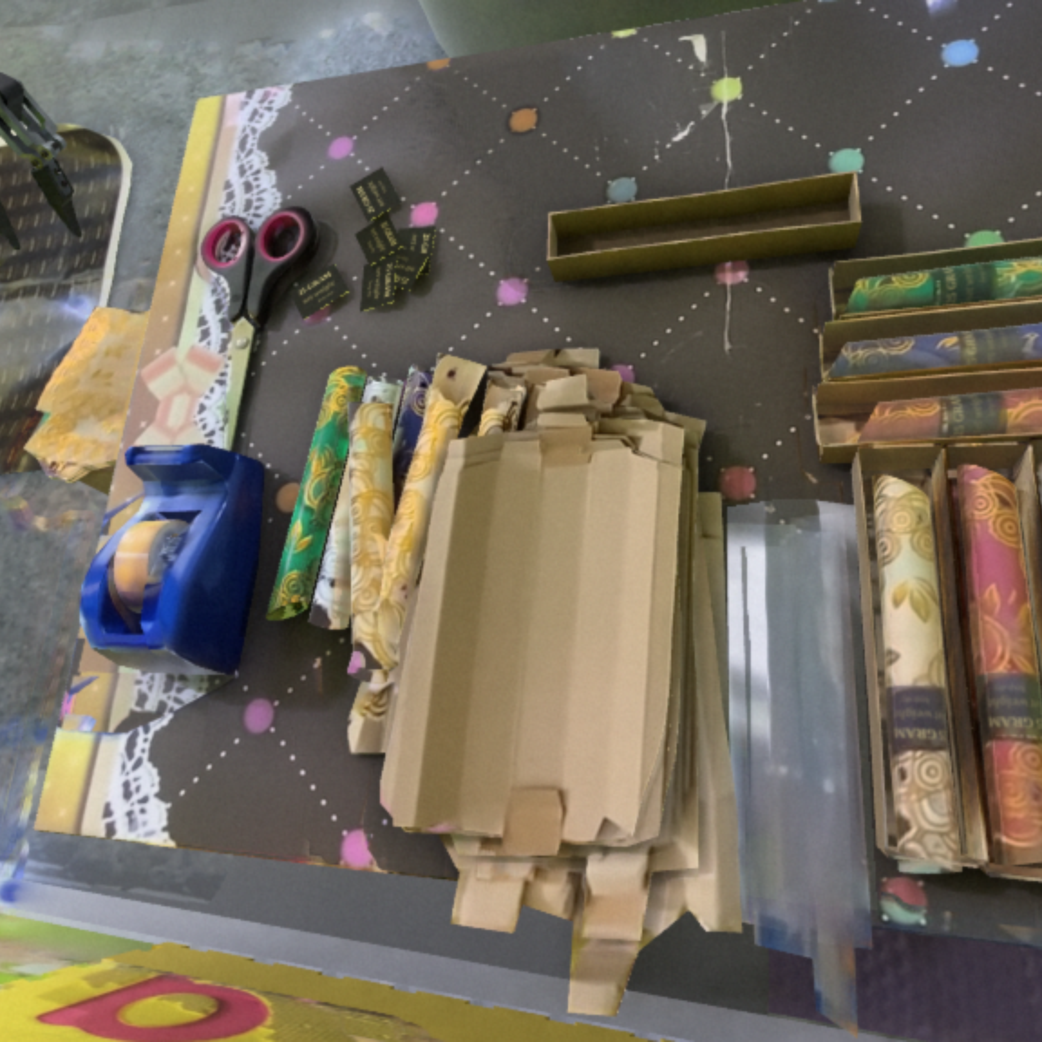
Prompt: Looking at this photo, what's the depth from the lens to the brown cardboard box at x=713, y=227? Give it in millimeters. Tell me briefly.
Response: I'd estimate 358 millimetres.

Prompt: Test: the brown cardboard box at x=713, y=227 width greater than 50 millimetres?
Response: No

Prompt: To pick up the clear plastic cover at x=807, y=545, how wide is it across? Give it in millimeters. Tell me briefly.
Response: Just about 44 millimetres.

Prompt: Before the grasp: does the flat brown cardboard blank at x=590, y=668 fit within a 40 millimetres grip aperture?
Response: No

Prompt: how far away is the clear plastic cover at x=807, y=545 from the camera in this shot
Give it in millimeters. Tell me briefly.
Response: Depth: 295 millimetres.

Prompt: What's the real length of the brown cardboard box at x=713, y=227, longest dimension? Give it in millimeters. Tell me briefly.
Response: close to 130 millimetres

